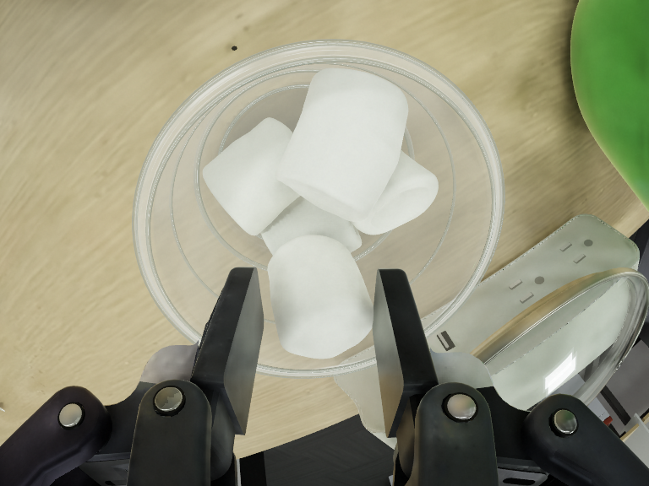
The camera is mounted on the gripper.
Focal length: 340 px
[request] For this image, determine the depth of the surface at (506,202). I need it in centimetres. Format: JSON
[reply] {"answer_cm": 16}
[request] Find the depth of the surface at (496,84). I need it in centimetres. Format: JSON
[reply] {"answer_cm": 12}
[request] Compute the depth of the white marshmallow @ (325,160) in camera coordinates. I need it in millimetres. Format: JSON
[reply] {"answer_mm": 70}
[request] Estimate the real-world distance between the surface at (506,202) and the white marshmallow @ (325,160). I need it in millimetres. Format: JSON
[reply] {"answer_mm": 126}
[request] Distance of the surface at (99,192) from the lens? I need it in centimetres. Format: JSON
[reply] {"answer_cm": 12}
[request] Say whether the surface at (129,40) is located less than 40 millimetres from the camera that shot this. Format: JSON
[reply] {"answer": false}
